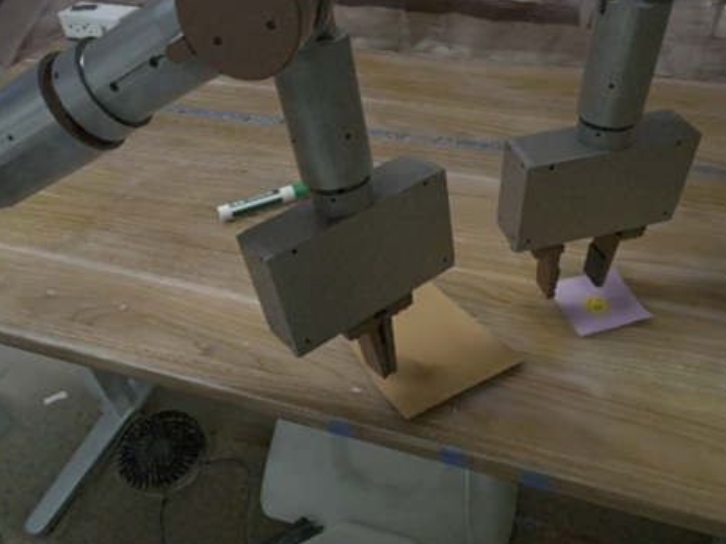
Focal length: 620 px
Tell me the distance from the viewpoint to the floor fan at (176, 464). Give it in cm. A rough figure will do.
about 141 cm
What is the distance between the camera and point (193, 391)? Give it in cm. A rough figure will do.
about 59 cm
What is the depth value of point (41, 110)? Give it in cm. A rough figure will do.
about 34 cm
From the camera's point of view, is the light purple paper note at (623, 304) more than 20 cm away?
yes
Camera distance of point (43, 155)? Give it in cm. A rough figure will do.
about 36 cm
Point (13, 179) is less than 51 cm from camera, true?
yes
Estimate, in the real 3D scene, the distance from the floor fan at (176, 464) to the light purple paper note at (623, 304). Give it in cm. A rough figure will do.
about 114 cm
